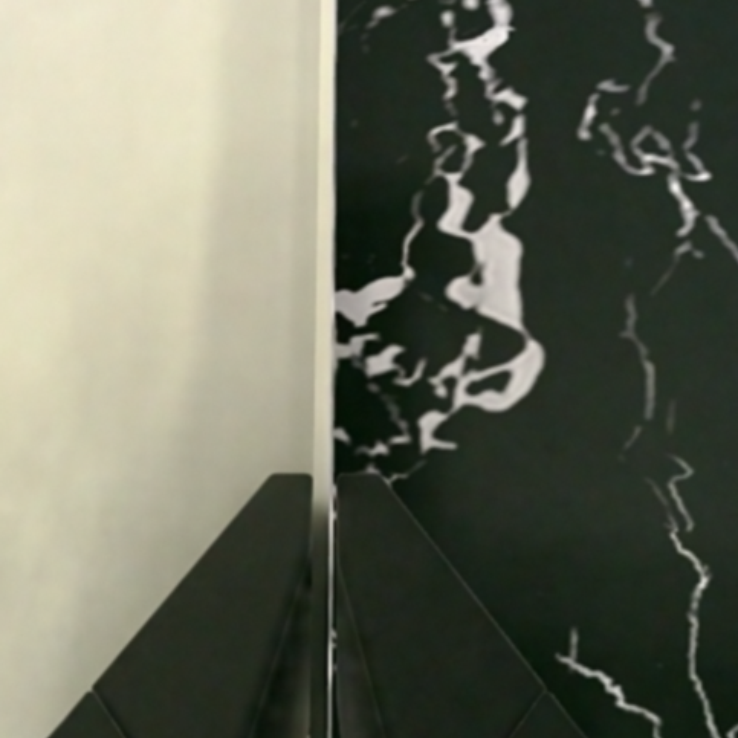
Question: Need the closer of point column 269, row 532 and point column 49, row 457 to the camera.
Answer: Point column 269, row 532

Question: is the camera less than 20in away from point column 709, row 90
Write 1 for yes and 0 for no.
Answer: 1

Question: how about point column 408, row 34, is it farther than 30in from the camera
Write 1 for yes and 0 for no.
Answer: 0

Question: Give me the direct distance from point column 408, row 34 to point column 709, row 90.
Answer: Approximately 3.2in

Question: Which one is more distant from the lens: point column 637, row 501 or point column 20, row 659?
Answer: Point column 637, row 501

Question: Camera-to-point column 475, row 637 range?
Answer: Approximately 2.6in

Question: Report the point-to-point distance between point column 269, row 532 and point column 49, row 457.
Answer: Approximately 3.2in

